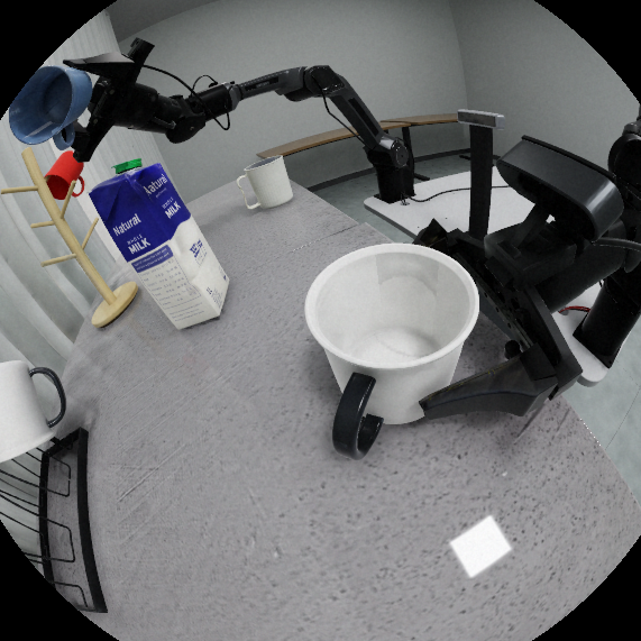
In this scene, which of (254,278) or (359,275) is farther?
(254,278)

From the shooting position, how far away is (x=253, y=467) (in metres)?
0.170

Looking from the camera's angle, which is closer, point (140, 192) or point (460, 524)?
point (460, 524)

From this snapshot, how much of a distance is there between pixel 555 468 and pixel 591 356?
244 mm

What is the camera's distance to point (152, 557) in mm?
120

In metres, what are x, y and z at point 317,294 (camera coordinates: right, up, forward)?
(-0.002, 0.015, 0.153)

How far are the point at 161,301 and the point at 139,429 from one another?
0.480ft

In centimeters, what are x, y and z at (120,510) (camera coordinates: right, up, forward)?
(-19.1, -18.0, 15.1)

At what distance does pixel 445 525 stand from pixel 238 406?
0.596 ft

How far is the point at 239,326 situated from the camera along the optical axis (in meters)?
0.281

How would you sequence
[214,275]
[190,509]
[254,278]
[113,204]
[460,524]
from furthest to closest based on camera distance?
[254,278]
[214,275]
[113,204]
[190,509]
[460,524]

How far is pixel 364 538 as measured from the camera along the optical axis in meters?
0.120

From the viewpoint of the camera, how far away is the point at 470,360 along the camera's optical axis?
183 mm

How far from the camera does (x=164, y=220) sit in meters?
0.217

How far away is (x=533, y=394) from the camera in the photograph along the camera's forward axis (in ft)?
0.299

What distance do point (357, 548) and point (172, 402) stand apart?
0.213 meters

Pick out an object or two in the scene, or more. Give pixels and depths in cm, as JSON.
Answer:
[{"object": "black wire rack", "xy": [83, 433], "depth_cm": 21.3}, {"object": "wooden mug tree", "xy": [102, 314], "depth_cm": 39.2}, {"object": "white cup", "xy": [383, 338], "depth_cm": 21.7}]

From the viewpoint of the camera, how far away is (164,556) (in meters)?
0.122
